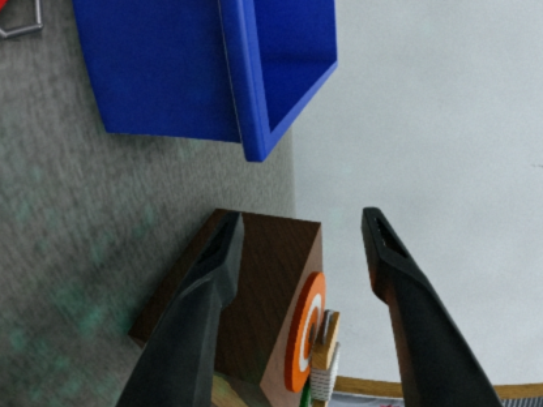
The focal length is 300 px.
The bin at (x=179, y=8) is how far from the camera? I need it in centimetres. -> 5.9
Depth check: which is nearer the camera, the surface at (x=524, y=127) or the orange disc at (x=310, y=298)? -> orange disc at (x=310, y=298)
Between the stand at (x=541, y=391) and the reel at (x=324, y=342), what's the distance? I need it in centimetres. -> 34.8
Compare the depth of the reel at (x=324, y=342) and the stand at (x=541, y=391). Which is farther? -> stand
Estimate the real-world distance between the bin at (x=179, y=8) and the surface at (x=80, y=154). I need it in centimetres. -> 5.8
